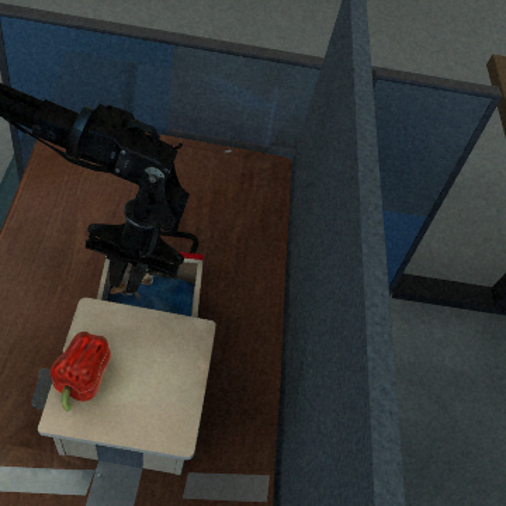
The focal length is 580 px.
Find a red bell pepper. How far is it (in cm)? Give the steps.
Pixel: (66, 375)
Opposite edges: (61, 395), (106, 338)
Size in the image = sqrt((106 - 61)^2 + (395 - 338)^2) = 73 px
Actual size ≈ 6.7 cm
Depth = focal length * actual size / size in the image = 580 * 6.7 / 73 = 53.2 cm
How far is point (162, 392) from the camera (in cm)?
58.1
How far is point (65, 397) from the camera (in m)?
0.53
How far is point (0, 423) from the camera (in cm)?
64.4
